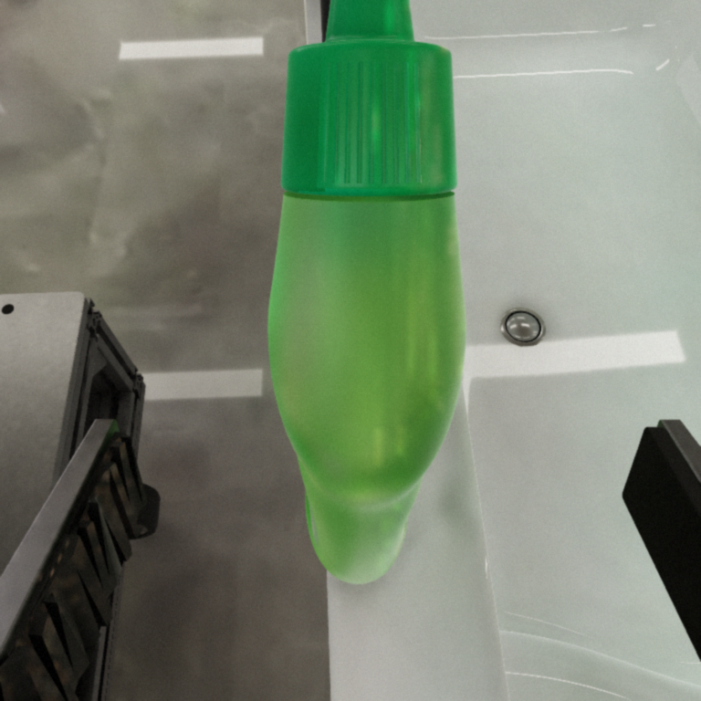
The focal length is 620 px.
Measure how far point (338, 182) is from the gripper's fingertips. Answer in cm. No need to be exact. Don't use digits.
Five centimetres.

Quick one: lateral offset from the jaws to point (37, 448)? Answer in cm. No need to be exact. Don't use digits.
Left by twenty-three centimetres.

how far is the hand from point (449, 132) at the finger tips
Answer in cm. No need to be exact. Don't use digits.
Six centimetres.

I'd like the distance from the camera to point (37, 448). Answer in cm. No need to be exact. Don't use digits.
Forty-five centimetres.

